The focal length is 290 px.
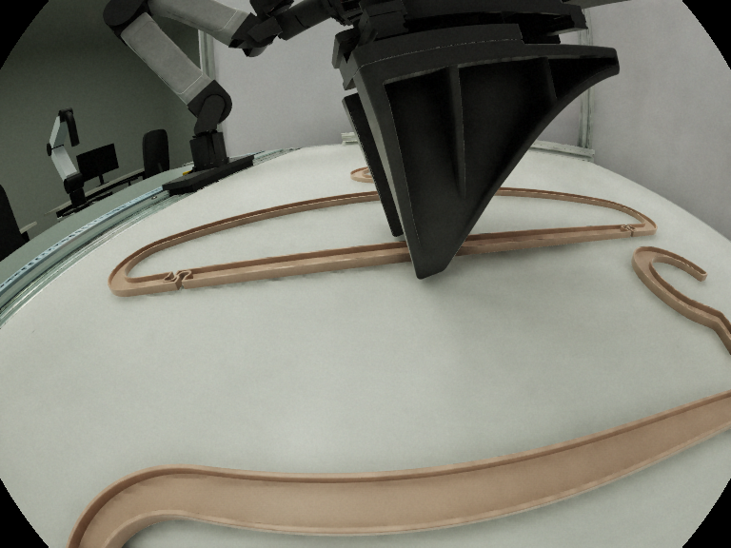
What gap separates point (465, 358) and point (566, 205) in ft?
0.67

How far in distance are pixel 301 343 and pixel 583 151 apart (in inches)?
28.60

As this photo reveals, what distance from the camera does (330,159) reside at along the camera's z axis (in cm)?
43.3

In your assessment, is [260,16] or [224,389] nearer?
[224,389]

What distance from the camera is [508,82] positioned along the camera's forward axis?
0.245 feet

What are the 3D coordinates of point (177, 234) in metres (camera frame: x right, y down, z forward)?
(-0.138, -0.029, 0.180)

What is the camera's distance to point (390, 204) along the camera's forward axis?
145 millimetres

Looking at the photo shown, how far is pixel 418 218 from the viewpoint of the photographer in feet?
0.33

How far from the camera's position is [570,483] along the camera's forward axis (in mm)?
39

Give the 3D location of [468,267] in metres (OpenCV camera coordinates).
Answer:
(0.046, -0.003, 0.123)

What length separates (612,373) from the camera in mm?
63

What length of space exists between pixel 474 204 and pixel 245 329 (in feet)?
0.31

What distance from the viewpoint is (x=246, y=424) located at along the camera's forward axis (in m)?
0.06

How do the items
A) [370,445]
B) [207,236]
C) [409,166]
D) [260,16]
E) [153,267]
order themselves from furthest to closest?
1. [260,16]
2. [207,236]
3. [153,267]
4. [409,166]
5. [370,445]

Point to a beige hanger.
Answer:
[261,267]

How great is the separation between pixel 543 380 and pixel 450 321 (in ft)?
0.12

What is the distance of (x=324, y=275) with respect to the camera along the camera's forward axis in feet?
0.41

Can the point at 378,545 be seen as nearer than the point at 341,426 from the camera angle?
Yes
